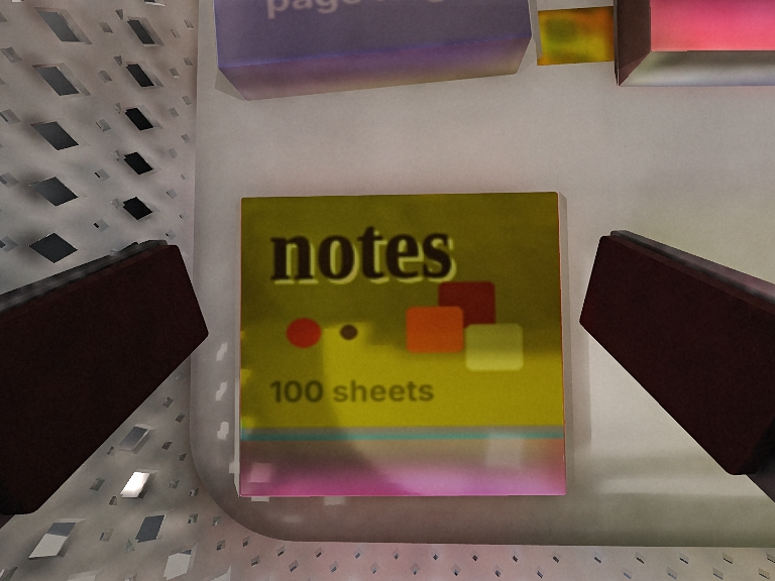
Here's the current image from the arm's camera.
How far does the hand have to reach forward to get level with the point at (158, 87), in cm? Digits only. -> 3.7
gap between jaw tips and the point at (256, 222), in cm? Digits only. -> 4.0
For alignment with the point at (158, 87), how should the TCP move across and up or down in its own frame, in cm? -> 6.4 left, then 4.4 up
